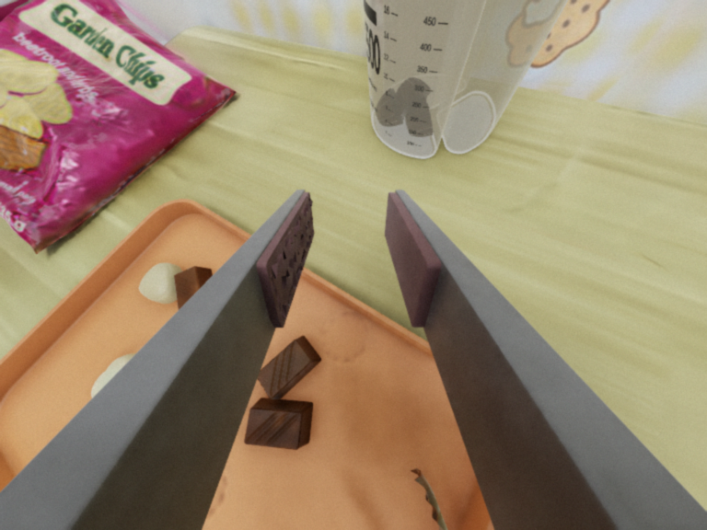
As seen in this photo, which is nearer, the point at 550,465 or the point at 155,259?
the point at 550,465

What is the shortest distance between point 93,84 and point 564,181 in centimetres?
45.9

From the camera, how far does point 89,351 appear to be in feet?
0.547

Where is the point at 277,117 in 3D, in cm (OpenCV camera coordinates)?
(-8.6, -16.7, 24.3)

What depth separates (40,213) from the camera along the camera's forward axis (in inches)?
7.76

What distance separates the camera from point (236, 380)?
35 mm

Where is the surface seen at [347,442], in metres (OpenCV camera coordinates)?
(-0.004, 0.107, 0.130)

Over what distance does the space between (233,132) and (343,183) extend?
15.1 centimetres

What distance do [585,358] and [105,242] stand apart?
39.8 centimetres

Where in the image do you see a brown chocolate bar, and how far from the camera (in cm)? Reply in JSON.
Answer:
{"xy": [291, 433], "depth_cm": 12.1}

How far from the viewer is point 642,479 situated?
0.054ft

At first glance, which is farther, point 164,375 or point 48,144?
point 48,144

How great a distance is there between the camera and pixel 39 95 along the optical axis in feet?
0.664

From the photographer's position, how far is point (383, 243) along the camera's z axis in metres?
0.176

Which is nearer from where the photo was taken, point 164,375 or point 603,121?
point 164,375

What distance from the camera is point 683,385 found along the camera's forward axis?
0.410 ft

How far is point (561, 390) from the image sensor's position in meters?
0.022

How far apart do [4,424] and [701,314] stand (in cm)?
47.9
